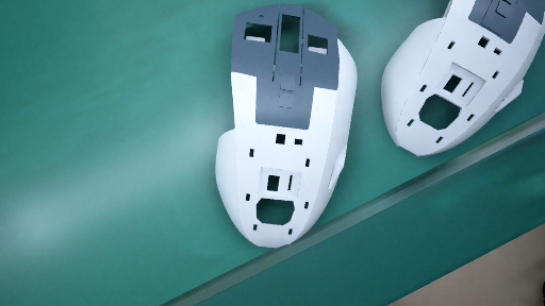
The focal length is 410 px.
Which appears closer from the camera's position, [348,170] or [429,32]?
[429,32]

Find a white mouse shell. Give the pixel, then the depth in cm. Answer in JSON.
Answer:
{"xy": [422, 68], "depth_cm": 18.8}

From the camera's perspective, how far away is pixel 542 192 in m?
0.207

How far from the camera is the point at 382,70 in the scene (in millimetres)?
211

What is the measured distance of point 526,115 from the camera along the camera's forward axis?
0.215 metres

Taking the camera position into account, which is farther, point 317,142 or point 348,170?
point 348,170

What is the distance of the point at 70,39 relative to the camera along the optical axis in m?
0.202

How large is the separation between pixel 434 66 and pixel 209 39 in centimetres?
11.0

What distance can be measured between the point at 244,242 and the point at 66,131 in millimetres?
104

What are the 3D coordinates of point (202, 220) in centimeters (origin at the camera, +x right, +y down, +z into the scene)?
(-3.5, 3.4, 20.3)

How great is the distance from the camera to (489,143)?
0.682 ft

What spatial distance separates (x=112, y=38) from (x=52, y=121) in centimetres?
5.1

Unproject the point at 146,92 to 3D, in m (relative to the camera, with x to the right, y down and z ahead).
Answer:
(-0.063, -0.030, 0.203)

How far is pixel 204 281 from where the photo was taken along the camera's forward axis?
0.202m

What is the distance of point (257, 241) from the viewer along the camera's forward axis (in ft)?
0.655

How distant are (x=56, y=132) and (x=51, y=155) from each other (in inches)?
0.46

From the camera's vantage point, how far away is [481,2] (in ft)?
0.583
